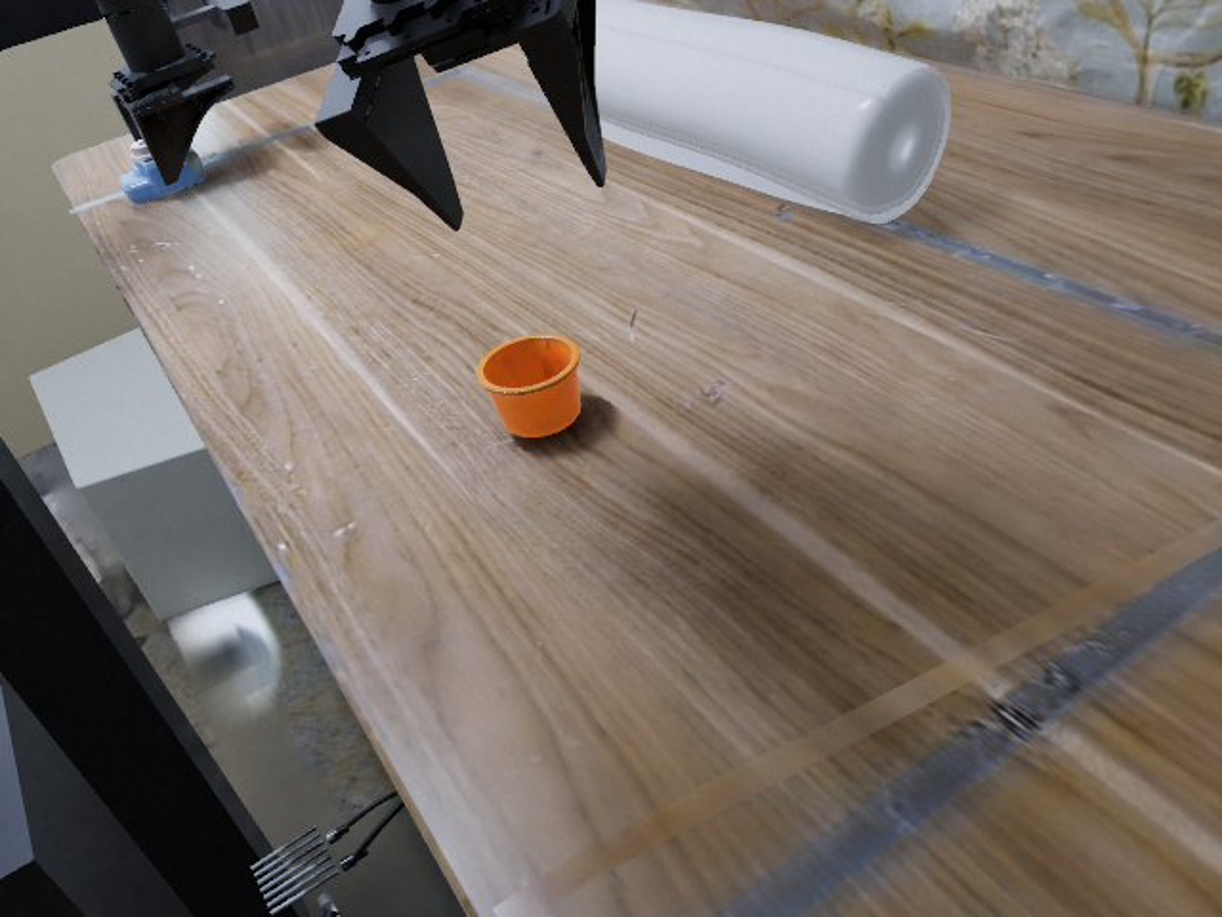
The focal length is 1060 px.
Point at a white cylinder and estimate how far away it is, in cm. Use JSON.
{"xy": [652, 83], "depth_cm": 86.6}
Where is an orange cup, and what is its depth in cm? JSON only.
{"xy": [526, 383], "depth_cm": 65.2}
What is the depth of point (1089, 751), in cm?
39.6
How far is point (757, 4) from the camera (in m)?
1.165
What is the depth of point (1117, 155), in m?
0.771
